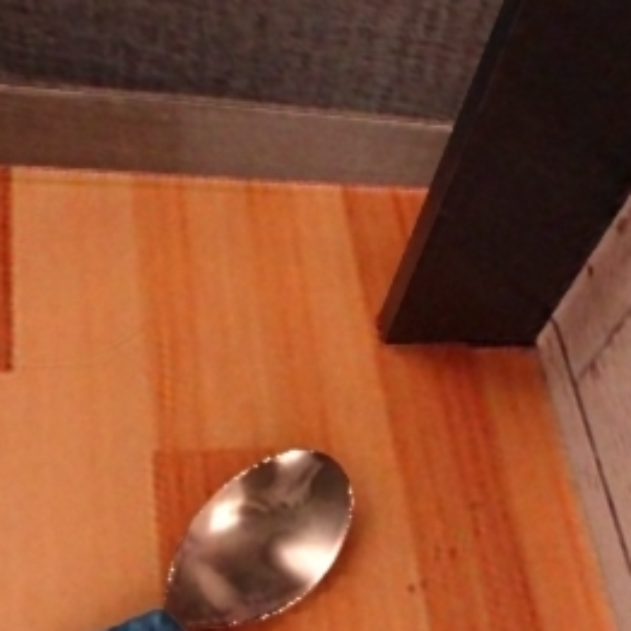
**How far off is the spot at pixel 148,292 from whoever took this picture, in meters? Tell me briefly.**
0.247 meters, roughly.

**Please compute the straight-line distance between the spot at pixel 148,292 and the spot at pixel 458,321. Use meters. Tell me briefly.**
That's roughly 0.084 meters.

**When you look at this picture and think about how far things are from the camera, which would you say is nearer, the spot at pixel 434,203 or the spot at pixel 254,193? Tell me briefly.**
The spot at pixel 434,203 is closest.

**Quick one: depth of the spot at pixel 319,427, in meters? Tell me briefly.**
0.230 meters.

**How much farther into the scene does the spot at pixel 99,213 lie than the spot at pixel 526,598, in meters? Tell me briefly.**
The spot at pixel 99,213 is farther by 0.053 meters.

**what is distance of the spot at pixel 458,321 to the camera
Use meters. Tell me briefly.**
The camera is 0.245 meters from the spot at pixel 458,321.

